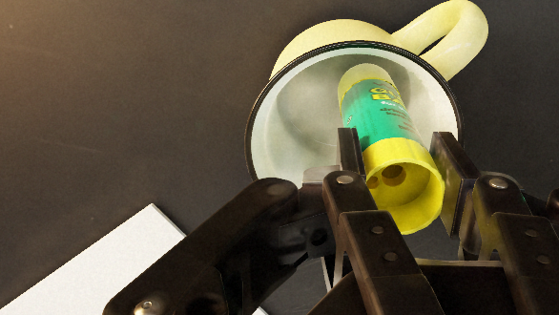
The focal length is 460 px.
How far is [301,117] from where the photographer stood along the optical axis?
0.922 ft

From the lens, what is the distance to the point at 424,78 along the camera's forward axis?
0.19 metres

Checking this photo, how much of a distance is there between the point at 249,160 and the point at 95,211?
0.554ft

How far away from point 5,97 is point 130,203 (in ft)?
0.32

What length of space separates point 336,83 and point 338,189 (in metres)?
0.16

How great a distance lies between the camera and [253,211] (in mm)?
110

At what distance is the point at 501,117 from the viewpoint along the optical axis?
0.28 metres

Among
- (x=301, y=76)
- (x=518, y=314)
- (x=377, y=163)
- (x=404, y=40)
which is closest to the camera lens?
(x=518, y=314)

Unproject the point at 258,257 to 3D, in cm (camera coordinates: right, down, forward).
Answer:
(-0.5, 2.4, 11.1)

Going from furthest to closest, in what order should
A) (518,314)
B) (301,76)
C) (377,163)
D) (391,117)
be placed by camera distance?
1. (301,76)
2. (391,117)
3. (377,163)
4. (518,314)

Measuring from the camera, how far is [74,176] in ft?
1.03

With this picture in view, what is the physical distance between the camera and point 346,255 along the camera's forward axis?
4.01 inches

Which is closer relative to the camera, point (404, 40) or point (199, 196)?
point (404, 40)

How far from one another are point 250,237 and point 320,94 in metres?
0.18

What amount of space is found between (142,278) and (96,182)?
245 millimetres

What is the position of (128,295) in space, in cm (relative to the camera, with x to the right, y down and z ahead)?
(-2.8, 2.5, 8.7)

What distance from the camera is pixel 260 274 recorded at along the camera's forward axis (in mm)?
114

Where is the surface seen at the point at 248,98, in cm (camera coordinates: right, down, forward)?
(-1.9, -3.6, 28.5)

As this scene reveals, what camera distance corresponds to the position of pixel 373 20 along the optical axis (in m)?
0.26

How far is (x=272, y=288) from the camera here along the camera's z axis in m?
0.12

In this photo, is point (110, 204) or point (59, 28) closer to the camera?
point (59, 28)
